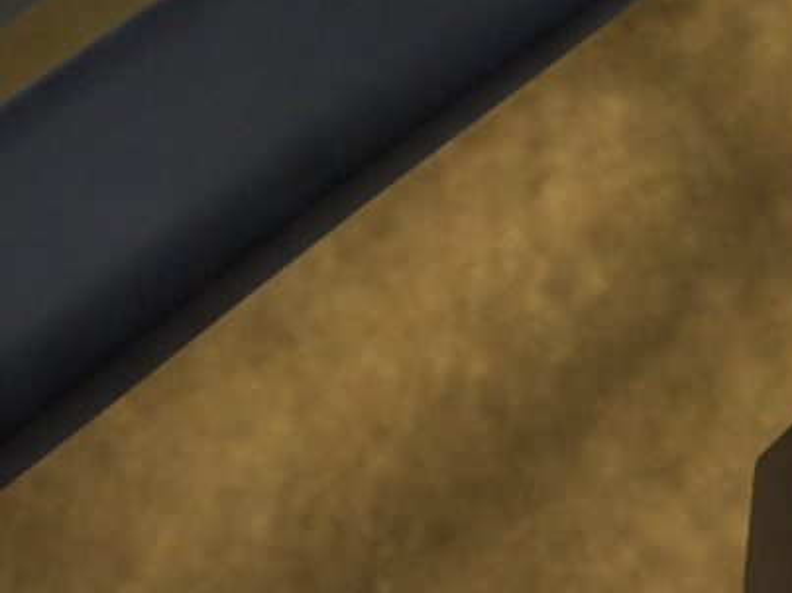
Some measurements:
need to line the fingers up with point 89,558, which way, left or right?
Left.
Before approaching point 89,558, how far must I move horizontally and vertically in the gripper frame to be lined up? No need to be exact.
Left: 9 centimeters; down: 12 centimeters.
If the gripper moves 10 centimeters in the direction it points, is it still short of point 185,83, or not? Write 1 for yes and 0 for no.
0
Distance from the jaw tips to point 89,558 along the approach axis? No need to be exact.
About 17 centimeters.
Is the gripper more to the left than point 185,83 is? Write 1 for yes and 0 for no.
0
